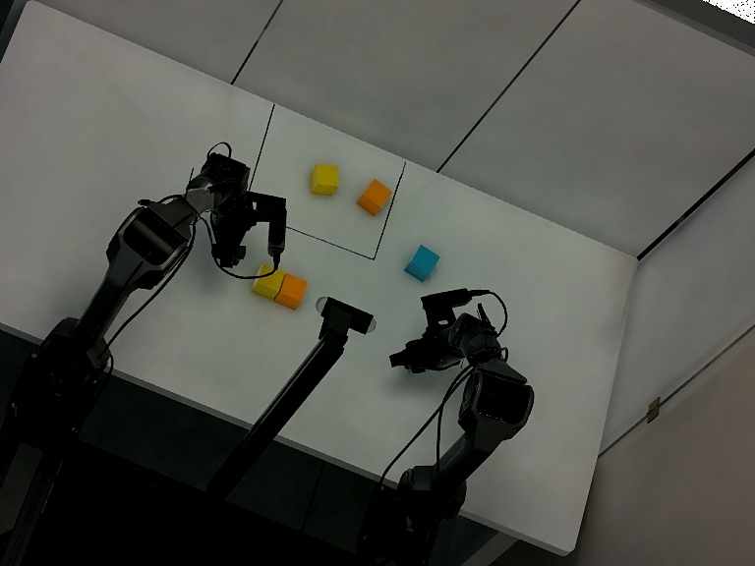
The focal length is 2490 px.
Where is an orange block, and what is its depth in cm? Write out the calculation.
Location: (294, 291)
Endpoints: (285, 306), (297, 277)
Size in pixels = √((297 - 285)² + (306 - 277)²) = 31 px
Actual size ≈ 5.5 cm
Depth = focal length × actual size / size in pixels = 2490 × 5.5 / 31 = 441.8 cm
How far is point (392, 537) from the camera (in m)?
4.027
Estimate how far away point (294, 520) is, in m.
4.915
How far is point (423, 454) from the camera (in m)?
4.214
